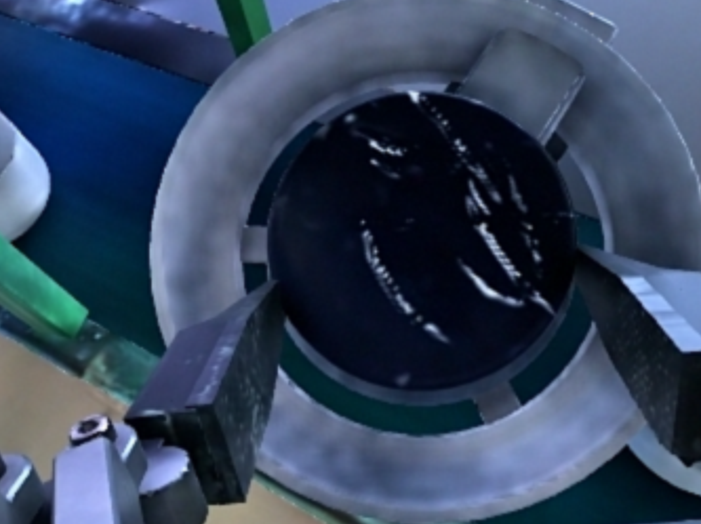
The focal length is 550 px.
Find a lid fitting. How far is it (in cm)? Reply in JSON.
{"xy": [396, 222], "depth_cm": 13.0}
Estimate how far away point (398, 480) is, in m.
0.13
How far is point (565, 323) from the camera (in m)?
0.56
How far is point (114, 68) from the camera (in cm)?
78.5
